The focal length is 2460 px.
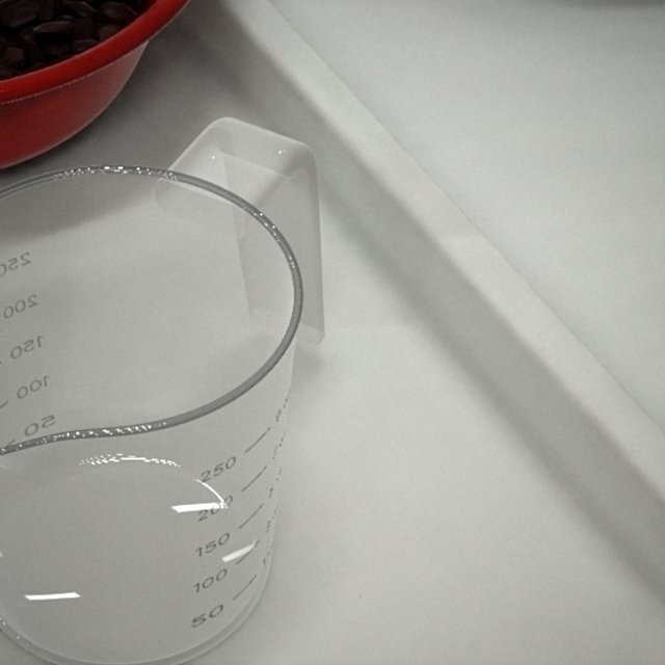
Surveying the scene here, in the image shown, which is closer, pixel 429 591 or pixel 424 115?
pixel 429 591

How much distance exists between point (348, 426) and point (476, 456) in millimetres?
33

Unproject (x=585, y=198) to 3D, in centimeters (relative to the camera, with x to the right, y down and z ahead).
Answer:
(7.0, -3.7, 68.3)

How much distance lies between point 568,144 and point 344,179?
7.8cm

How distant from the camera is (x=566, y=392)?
58.7 centimetres

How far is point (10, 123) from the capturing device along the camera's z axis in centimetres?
63.9

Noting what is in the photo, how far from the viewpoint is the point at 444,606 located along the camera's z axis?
1.868 ft

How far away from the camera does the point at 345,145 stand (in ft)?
2.14

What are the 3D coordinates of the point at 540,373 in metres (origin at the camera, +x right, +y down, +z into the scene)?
(0.050, 0.010, 0.595)

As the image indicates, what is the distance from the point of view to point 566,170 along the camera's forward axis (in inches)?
27.20

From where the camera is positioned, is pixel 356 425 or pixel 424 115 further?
pixel 424 115

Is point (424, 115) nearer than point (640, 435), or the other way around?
point (640, 435)

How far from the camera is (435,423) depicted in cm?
61.1

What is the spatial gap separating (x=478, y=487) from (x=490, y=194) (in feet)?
0.38

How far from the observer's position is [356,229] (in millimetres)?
655

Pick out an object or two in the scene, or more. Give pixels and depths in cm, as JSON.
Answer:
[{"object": "red bowl", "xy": [58, 107], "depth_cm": 64.5}]

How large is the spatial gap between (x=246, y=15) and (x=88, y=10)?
0.145 ft

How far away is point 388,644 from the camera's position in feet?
1.84
